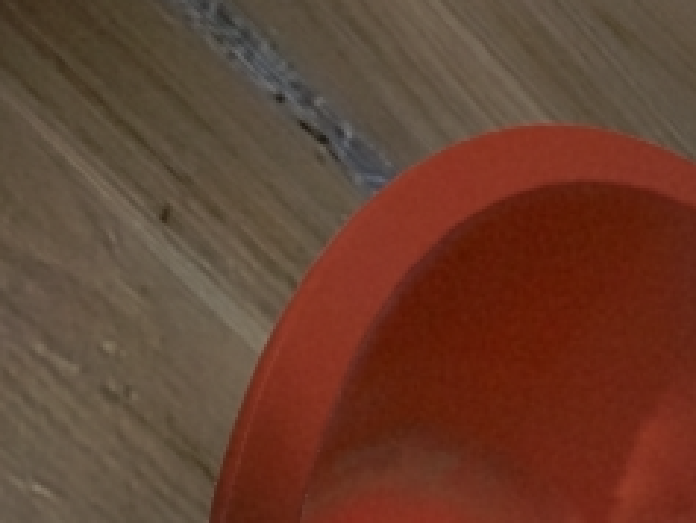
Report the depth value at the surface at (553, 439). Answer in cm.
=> Close to 18 cm.
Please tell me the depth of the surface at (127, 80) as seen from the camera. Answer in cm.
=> 26 cm, roughly.
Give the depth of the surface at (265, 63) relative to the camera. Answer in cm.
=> Looks like 30 cm.
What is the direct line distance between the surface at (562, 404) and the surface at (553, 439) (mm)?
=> I get 9 mm.
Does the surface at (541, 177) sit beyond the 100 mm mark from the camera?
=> yes
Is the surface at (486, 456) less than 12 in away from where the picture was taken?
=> yes
